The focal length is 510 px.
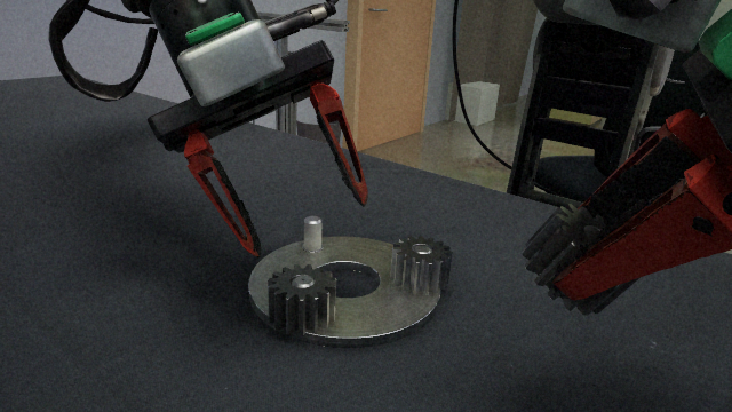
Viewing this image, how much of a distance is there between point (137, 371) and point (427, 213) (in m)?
0.30

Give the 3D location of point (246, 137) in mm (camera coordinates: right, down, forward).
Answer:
(-171, -97, 724)

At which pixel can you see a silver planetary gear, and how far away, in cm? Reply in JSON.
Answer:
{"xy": [288, 298], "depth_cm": 29.4}

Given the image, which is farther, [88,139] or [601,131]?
[601,131]

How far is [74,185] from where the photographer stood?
52.4 cm

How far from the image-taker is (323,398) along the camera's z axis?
0.27m

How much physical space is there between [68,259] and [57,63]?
17.1 centimetres

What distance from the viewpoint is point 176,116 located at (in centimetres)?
27.4

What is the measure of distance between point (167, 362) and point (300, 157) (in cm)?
39.6

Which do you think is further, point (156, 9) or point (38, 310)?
point (38, 310)

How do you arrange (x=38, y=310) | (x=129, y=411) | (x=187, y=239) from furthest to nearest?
(x=187, y=239)
(x=38, y=310)
(x=129, y=411)

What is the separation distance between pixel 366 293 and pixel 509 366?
0.11 meters

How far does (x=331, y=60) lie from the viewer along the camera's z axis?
0.29m

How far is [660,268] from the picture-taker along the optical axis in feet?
0.58

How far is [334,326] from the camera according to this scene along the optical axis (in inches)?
12.32

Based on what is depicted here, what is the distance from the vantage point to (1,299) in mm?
335

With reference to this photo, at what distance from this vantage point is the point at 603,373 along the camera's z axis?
298 millimetres

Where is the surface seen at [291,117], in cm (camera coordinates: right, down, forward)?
(-24.4, -28.9, 164.7)
